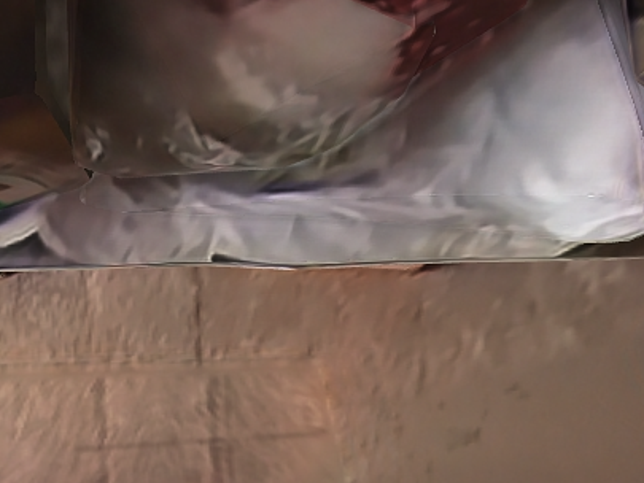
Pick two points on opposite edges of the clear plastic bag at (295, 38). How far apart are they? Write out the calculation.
Real size ~ 21.6 cm
Edges: (68, 38), (432, 38)
Apparent size = 432 - 68 = 364 px
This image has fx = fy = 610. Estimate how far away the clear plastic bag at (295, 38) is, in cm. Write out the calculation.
Depth = focal length * real size / apparent size = 610 * 21.6 / 364 = 36.2 cm
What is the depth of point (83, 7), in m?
0.337
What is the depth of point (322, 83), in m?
0.373
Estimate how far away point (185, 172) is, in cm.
42.7
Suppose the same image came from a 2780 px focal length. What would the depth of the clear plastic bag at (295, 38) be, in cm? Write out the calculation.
Depth = focal length * real size / apparent size = 2780 * 21.6 / 364 = 165.0 cm
